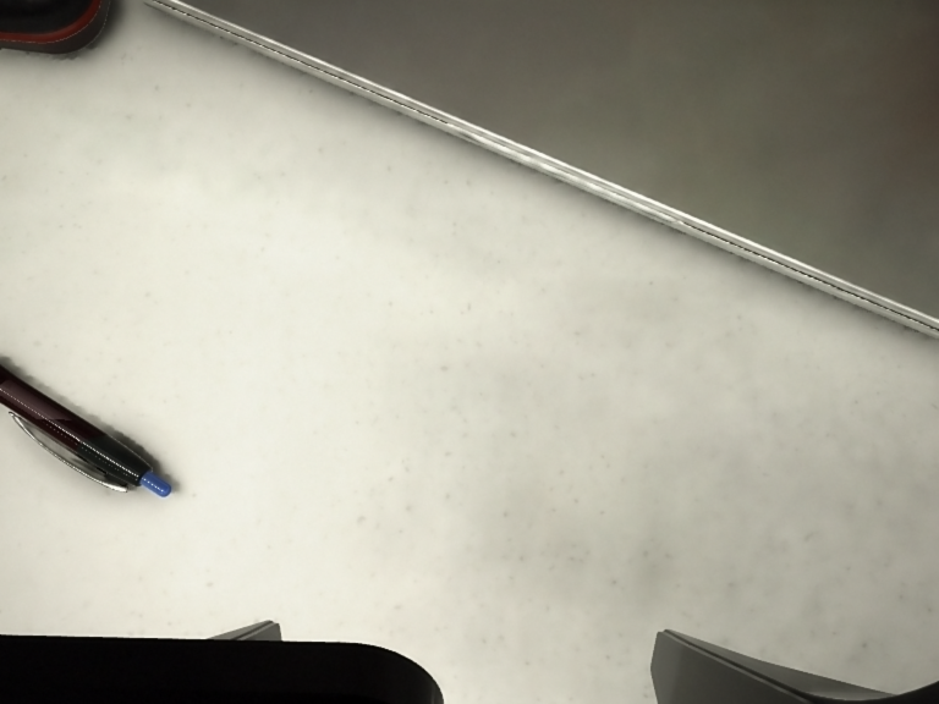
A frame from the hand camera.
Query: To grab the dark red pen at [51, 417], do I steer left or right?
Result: left
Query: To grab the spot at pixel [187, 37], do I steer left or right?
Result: left
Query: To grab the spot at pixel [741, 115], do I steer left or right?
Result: right
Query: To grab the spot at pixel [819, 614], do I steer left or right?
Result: right
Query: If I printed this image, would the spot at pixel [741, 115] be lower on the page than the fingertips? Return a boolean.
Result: False
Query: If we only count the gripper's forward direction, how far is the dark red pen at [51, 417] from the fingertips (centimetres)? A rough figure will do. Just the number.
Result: 11
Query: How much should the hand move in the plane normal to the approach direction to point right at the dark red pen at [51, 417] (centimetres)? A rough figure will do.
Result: 14 to the left, 2 down
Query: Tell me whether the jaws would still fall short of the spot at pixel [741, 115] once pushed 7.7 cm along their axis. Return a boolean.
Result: True
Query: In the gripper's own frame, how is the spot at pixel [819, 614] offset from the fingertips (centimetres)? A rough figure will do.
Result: 12 to the right, 8 down, 8 forward
